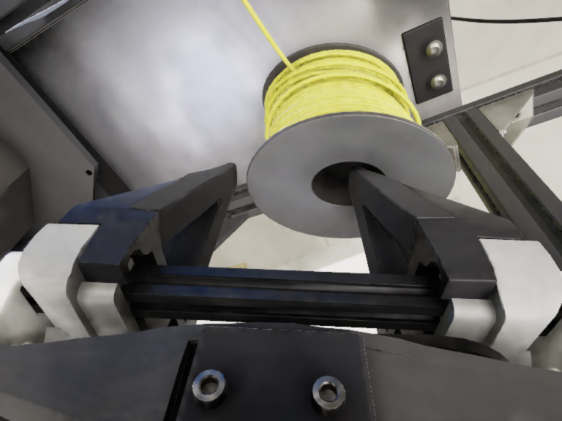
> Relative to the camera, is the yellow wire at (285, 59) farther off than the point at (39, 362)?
Yes.
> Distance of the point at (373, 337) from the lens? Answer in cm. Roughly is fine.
The camera is separated from the point at (373, 337) by 6 centimeters.
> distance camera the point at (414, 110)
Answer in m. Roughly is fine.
The distance from the camera to the point at (414, 110) is 0.18 meters.
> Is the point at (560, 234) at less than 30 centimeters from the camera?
Yes.
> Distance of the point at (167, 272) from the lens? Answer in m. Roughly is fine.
The point at (167, 272) appears at a camera distance of 0.09 meters.
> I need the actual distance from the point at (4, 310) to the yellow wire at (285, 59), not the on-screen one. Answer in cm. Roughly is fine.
In the real scene, the point at (4, 310) and the yellow wire at (285, 59) are separated by 17 centimeters, point to point.
